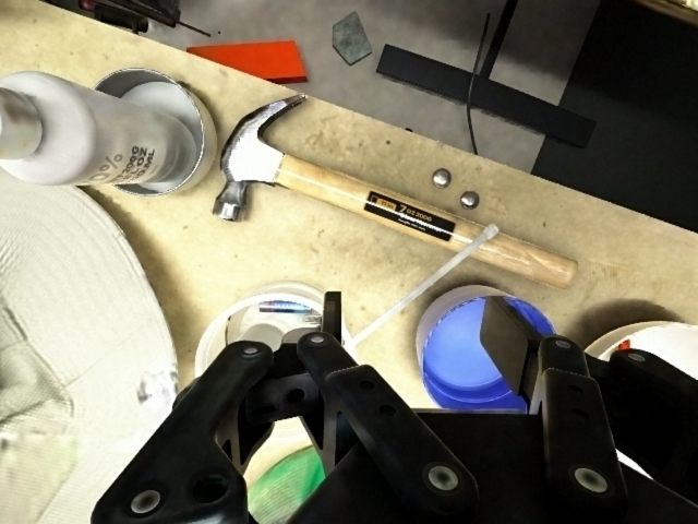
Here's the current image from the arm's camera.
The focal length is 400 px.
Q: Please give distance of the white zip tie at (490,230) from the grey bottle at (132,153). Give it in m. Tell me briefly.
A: Roughly 0.226m in a straight line.
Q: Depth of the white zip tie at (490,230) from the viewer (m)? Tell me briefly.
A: Estimated at 0.275m.
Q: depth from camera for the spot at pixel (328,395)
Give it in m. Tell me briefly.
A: Looks like 0.096m.
